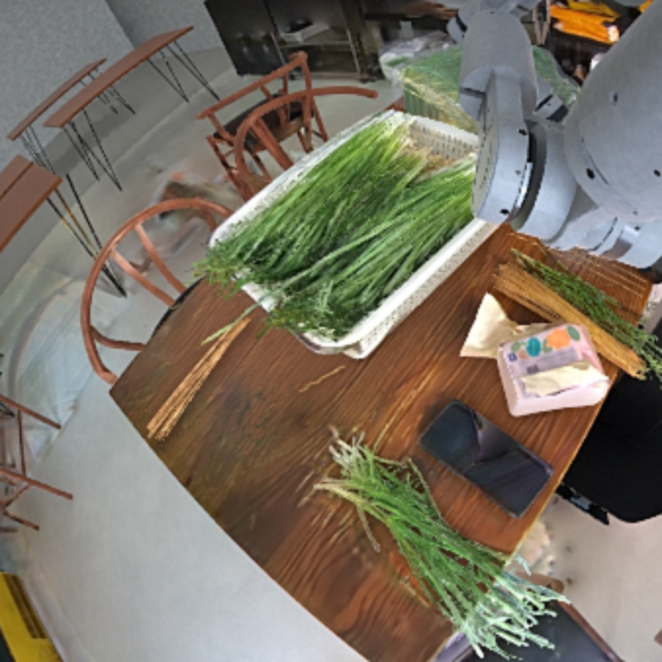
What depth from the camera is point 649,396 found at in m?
0.668

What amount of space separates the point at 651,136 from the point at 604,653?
0.840 m

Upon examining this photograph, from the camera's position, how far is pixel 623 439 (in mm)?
822

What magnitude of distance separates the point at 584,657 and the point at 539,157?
0.806 meters

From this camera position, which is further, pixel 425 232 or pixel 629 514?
pixel 629 514

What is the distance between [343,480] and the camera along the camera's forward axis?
20.00 inches

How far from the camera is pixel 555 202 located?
250 mm

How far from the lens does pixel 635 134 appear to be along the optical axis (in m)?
0.124

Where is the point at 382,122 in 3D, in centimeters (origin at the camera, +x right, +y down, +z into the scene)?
(8.3, -36.0, 66.4)

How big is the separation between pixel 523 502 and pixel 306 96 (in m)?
1.293

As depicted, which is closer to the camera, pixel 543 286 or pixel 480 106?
pixel 480 106

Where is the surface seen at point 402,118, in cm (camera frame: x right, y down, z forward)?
(12.0, -38.0, 68.2)

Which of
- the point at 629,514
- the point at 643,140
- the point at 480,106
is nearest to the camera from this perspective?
the point at 643,140

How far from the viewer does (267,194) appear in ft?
2.257

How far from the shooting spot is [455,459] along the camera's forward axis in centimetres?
48.2

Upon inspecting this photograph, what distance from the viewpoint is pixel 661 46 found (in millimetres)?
88

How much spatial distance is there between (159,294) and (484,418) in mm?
1043
